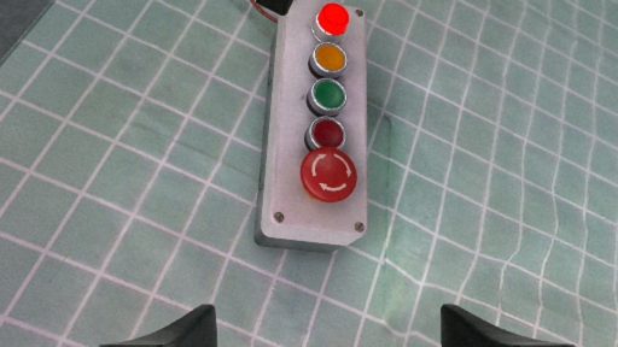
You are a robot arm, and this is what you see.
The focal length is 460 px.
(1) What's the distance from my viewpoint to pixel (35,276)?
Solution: 11.7 inches.
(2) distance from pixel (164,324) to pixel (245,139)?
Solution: 5.9 inches.
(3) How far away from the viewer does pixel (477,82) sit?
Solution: 18.5 inches.
